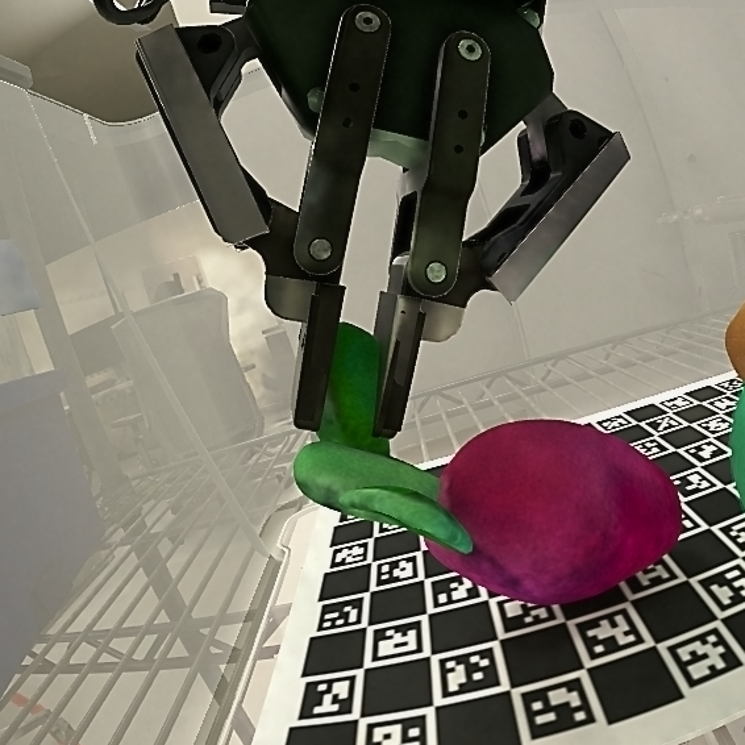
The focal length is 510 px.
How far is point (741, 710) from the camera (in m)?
0.072
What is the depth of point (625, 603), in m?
0.121
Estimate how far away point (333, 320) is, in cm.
12.0
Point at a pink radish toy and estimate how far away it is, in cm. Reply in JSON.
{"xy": [491, 500], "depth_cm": 10.9}
